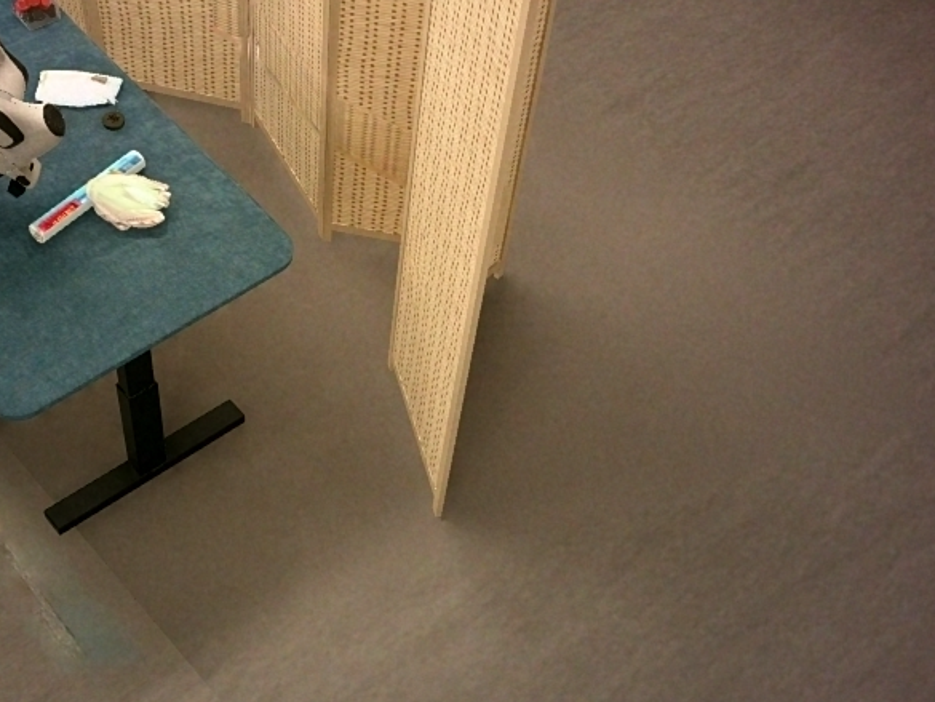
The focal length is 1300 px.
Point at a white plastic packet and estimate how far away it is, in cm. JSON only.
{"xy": [98, 87], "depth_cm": 302.0}
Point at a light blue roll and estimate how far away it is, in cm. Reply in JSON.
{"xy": [61, 215], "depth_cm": 274.9}
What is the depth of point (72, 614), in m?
3.05
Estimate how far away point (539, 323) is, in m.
3.71
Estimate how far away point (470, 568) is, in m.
3.22
